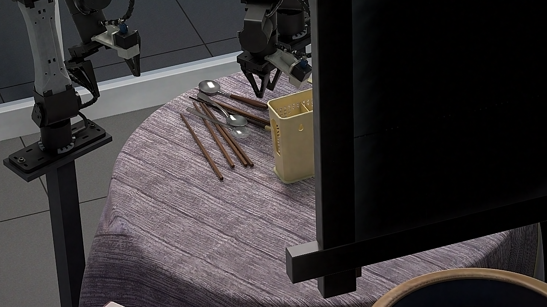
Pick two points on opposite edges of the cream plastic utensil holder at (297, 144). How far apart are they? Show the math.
True size ≈ 17.2 cm
Opposite edges: (289, 94), (297, 181)
Apparent size = √((297 - 289)² + (181 - 94)²) = 87 px
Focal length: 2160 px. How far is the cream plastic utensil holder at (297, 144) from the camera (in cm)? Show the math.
Distance from the camera = focal length × true size / apparent size = 2160 × 17.2 / 87 = 427.0 cm
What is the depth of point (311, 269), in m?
3.038
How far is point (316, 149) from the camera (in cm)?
294.7
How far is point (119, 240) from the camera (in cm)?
412.2
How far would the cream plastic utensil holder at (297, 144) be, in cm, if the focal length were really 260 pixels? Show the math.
Distance from the camera = focal length × true size / apparent size = 260 × 17.2 / 87 = 51.4 cm
